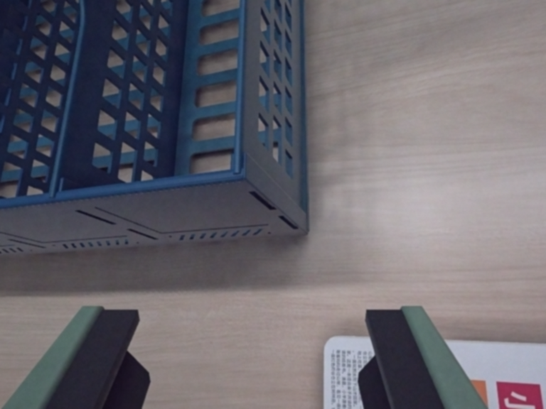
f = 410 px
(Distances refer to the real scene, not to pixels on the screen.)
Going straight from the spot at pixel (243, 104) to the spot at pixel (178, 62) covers 14.6 centimeters.
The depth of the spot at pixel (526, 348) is 16.4 centimeters.
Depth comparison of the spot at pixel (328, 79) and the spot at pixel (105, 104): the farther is the spot at pixel (328, 79).
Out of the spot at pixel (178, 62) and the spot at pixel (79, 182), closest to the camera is the spot at pixel (79, 182).
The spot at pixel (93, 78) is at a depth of 19.5 centimeters.
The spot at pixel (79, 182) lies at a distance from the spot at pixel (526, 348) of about 19.9 centimeters.
